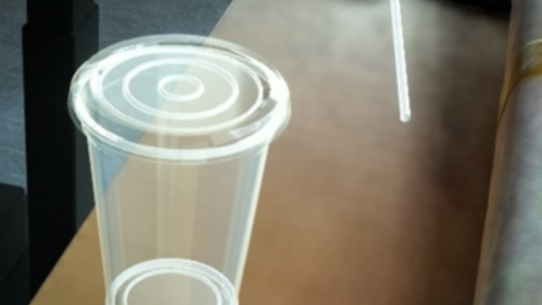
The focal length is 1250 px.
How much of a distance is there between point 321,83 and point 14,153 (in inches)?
48.55

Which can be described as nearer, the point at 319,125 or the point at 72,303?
the point at 72,303

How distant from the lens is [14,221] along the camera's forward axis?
1.531 meters

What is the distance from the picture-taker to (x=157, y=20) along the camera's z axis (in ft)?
7.761

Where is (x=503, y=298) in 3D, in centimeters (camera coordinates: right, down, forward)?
(10.3, 6.5, 56.1)

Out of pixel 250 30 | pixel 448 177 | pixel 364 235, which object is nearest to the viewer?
pixel 364 235

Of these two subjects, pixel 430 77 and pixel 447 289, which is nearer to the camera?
pixel 447 289

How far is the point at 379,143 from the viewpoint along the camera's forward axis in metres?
0.745

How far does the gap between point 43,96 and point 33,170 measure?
98 millimetres

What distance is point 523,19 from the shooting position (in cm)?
78.1

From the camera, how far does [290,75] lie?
2.648 ft

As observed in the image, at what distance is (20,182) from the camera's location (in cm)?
189.0

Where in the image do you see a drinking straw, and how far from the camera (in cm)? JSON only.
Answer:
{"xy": [398, 45], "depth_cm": 81.4}

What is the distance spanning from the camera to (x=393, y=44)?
85.2 centimetres

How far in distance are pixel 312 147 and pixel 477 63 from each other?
0.534 feet

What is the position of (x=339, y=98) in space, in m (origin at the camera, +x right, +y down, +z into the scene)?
(0.043, -0.034, 0.787)

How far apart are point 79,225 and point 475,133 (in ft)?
2.370

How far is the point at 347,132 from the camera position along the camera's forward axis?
2.473 feet
